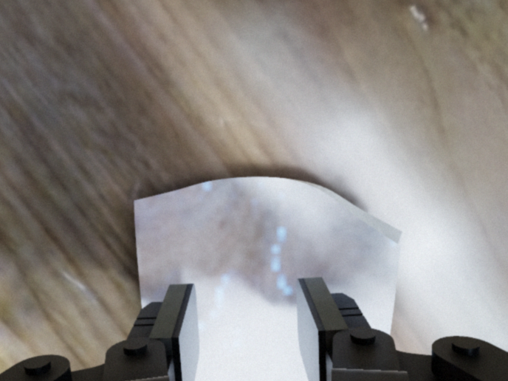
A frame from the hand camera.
Do I correct left or right to get aligned with the point at 449,28?
A: right B: left
Answer: A: right
How far left/right must the TCP travel to sit in line with the point at 377,49?
A: right 3.9 centimetres B: left 3.9 centimetres
Answer: A: right 3.9 centimetres
Tell me whether the jaws would still fall short of the point at 377,49 once pushed 1 centimetre along their axis.
A: No B: Yes
Answer: B: Yes
How far is the point at 449,28 displaced vertically from the end effector's aim, in the end effector frame?
A: down 8.0 centimetres B: up 8.0 centimetres
Answer: B: up 8.0 centimetres
